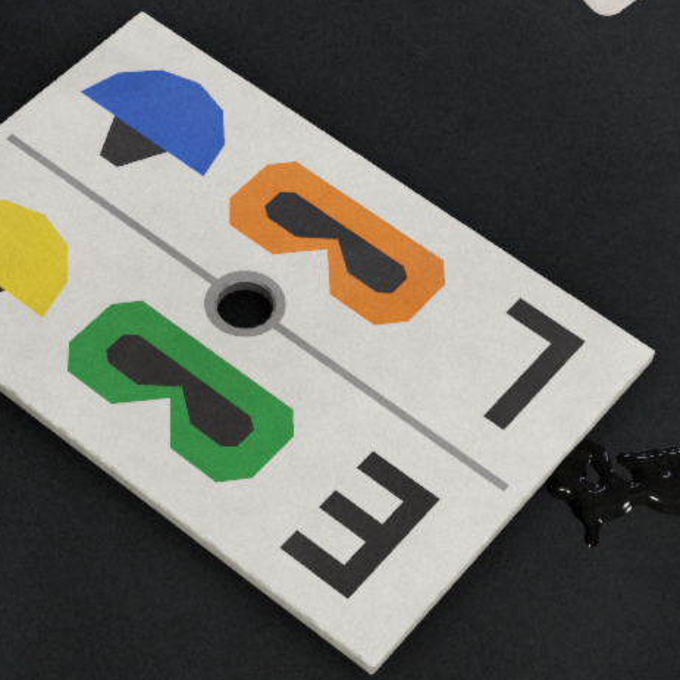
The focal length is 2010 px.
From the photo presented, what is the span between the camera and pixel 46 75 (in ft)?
1.149

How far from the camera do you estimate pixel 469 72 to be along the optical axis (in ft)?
1.163

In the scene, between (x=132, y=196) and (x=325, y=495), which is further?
(x=132, y=196)

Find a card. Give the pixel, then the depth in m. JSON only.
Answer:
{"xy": [351, 456], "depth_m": 0.305}

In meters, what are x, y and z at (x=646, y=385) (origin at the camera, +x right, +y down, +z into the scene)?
(0.049, 0.007, 0.319)

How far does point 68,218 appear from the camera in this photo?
32.8 cm

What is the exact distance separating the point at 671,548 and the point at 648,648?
0.057ft

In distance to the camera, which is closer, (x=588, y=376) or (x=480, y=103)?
(x=588, y=376)

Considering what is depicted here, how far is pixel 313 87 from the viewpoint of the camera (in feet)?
1.152

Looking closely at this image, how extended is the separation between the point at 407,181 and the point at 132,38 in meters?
0.055

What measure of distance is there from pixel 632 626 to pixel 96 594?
79 mm

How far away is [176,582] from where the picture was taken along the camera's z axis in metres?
0.296

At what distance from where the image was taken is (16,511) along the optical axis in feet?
0.990

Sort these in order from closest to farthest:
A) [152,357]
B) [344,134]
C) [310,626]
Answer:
[310,626]
[152,357]
[344,134]

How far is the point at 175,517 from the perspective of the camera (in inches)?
11.74

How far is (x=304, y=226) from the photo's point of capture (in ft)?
1.081

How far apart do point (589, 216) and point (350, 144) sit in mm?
43

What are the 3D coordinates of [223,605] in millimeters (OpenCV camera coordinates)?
(-17, 39, 294)
